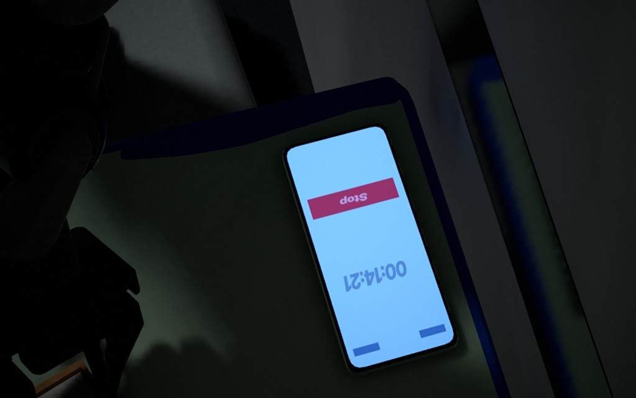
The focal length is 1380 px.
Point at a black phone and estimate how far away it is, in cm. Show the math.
Location: (351, 253)
Edge pixels: (335, 134), (405, 362)
Span in pixels = √((405 − 335)² + (362 − 134)²) = 239 px
Real span ≈ 16.2 cm
Distance = focal length × real span ÷ span in pixels = 1380 × 16.2 ÷ 239 = 93.5 cm
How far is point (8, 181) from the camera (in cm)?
73.5
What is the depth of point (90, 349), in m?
0.835
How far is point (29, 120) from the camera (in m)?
0.694
